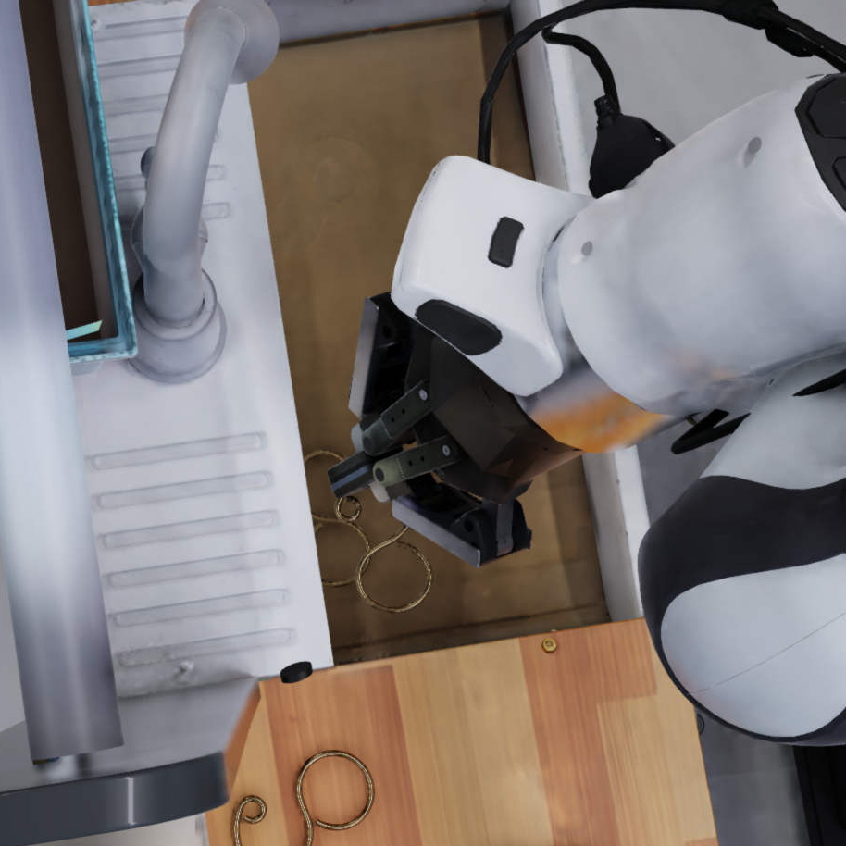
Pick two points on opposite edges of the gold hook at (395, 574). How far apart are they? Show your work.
Real span: about 3.6 cm
Opposite edges: (362, 598), (425, 555)
Apparent span = sqrt((425 - 362)^2 + (598 - 555)^2) = 76 px
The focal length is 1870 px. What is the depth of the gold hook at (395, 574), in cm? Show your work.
Distance from the camera = focal length * real span / apparent span = 1870 * 3.6 / 76 = 88.6 cm
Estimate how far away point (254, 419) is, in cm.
86.7
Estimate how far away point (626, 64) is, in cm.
150.4
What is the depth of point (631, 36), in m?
1.507
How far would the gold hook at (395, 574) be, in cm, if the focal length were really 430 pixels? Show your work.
Distance from the camera = focal length * real span / apparent span = 430 * 3.6 / 76 = 20.4 cm
